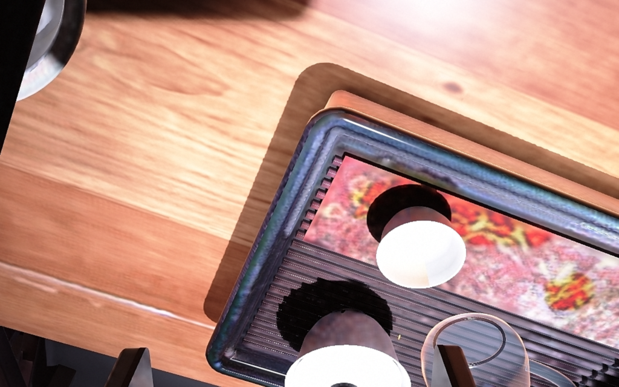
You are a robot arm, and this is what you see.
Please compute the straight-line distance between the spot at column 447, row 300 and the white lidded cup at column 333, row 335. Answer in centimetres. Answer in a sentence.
The estimated distance from the white lidded cup at column 333, row 335 to the spot at column 447, row 300 is 9.9 cm.
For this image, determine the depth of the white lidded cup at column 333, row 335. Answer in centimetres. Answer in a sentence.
From where the picture was taken, the white lidded cup at column 333, row 335 is about 39.9 cm away.
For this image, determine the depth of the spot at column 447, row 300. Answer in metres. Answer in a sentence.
From the viewpoint of this photo, the spot at column 447, row 300 is 0.439 m away.
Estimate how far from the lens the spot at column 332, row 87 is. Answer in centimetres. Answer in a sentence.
Relative to the camera, the spot at column 332, row 87 sits at a depth of 39.2 cm.
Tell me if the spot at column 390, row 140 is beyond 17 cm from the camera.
Yes.
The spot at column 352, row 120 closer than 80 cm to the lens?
Yes.
